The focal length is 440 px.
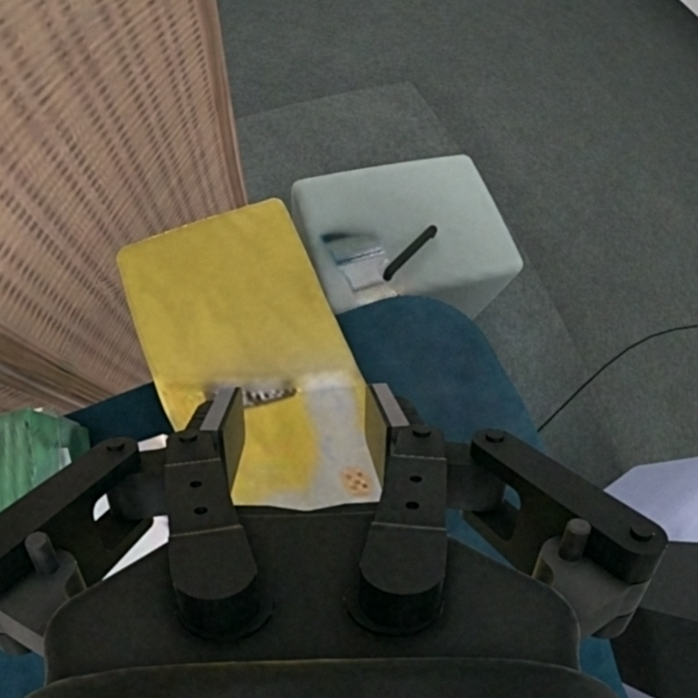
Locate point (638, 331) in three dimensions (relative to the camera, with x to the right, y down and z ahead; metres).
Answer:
(0.891, -0.041, 1.170)

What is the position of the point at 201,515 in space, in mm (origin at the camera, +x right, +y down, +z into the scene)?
(-25, 29, 70)

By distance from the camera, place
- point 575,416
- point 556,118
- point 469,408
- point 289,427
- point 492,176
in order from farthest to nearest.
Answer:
point 556,118
point 492,176
point 575,416
point 469,408
point 289,427

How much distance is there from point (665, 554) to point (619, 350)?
850mm

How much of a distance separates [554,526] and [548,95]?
6.132 ft

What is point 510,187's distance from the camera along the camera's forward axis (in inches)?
49.91

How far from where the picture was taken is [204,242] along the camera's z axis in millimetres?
230

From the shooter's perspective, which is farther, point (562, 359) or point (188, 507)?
point (562, 359)

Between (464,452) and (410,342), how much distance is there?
6.72 inches

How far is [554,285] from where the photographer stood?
118.0 cm

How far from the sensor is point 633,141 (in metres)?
1.435

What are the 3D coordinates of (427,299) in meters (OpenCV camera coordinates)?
(0.052, -0.033, 0.292)

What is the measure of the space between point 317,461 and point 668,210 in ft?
5.852

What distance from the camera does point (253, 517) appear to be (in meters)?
0.080

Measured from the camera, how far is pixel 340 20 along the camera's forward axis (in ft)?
4.792

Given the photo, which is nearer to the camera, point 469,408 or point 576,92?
point 469,408

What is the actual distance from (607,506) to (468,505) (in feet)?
0.131

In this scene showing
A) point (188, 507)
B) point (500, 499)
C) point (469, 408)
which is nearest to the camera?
point (188, 507)

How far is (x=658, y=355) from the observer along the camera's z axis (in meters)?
1.156

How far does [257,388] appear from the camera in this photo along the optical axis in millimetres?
209

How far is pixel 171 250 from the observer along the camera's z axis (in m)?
0.227

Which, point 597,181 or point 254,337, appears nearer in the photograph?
point 254,337

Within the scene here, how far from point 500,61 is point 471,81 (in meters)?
0.245
